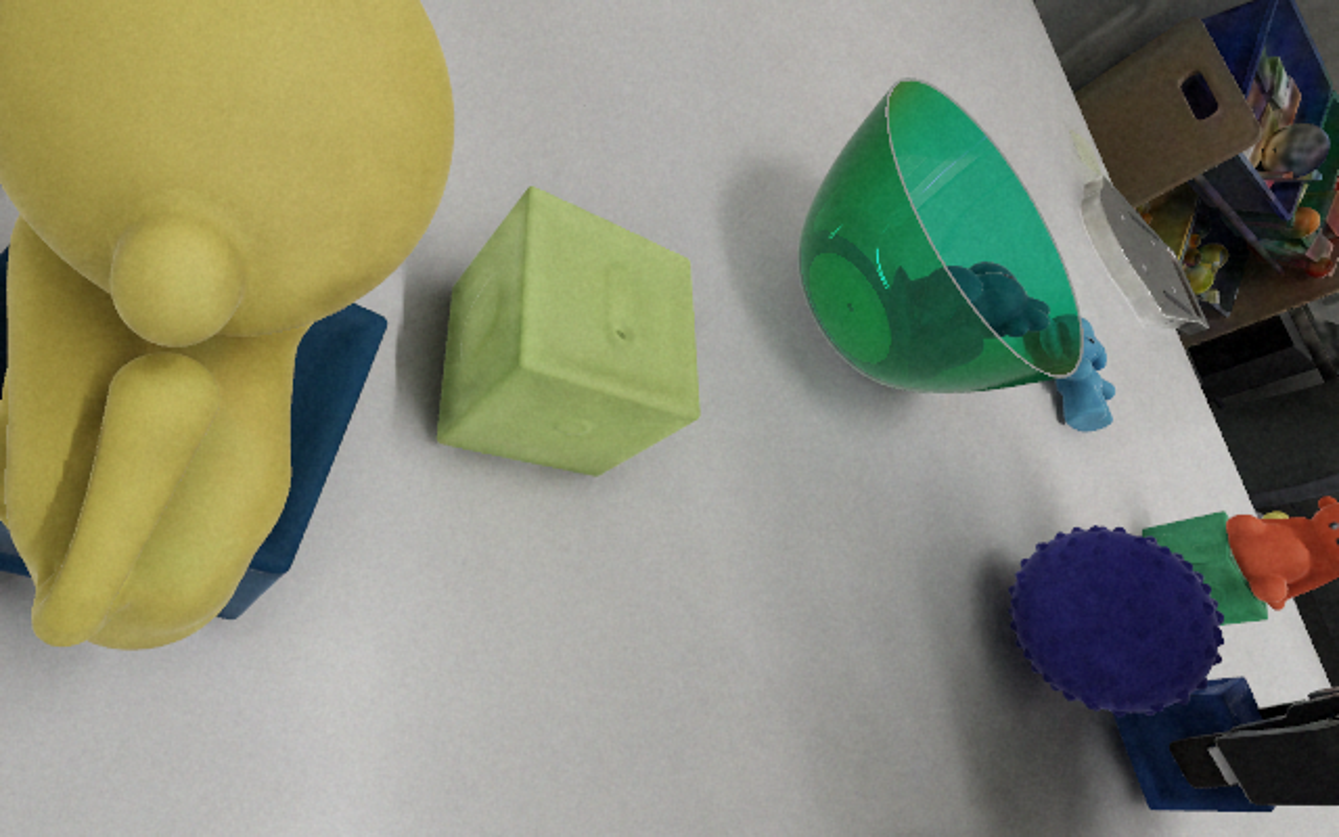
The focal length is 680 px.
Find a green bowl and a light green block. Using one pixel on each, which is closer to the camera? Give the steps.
Green bowl: at (938, 191), depth: about 36.9 cm
Light green block: at (603, 300), depth: about 17.9 cm
Compare the depths: 17.9 < 36.9
Closer: light green block
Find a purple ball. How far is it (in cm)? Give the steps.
Pixel: (1114, 651)
Edges: (1116, 527), (1116, 715)
Apparent span = 715 - 527 = 188 px
Real span: about 8.4 cm
Distance from the camera = focal length * real span / apparent span = 680 * 8.4 / 188 = 30.4 cm
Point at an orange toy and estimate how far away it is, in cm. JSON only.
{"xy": [1271, 570], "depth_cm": 43.9}
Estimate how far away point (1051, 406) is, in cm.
49.7
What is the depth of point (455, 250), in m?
0.222
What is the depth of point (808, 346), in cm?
32.9
